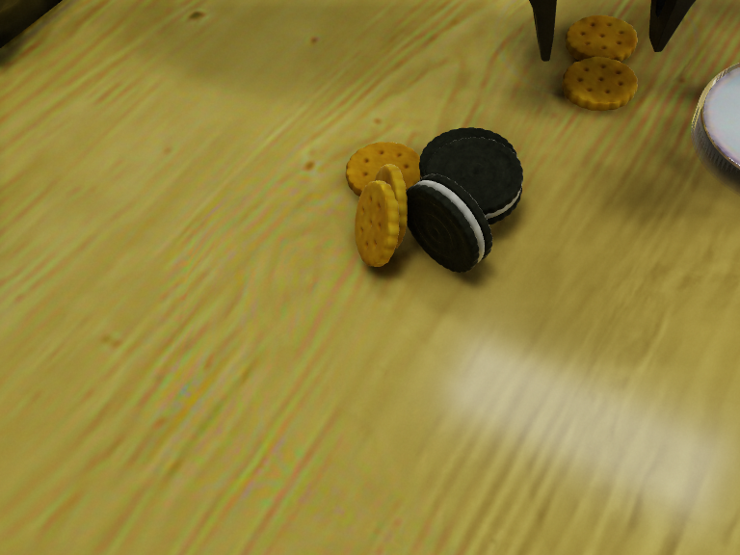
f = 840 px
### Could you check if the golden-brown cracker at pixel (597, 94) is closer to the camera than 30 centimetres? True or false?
false

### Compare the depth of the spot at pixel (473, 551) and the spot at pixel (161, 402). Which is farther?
the spot at pixel (161, 402)

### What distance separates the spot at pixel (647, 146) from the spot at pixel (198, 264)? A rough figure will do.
20 centimetres

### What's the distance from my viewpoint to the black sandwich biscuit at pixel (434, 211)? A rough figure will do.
32 centimetres

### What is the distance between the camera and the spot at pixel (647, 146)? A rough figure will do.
37 centimetres

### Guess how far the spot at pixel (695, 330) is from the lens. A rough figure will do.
31 centimetres

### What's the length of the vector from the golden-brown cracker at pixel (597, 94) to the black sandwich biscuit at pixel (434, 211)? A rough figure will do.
12 centimetres

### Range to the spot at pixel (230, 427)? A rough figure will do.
31 centimetres

